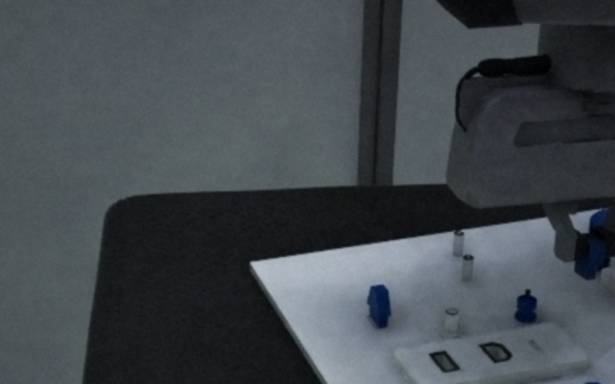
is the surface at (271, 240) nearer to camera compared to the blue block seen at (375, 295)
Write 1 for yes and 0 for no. 0
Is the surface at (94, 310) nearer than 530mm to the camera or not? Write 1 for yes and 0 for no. 0
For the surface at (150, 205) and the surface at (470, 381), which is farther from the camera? The surface at (150, 205)
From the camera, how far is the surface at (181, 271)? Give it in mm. 967mm
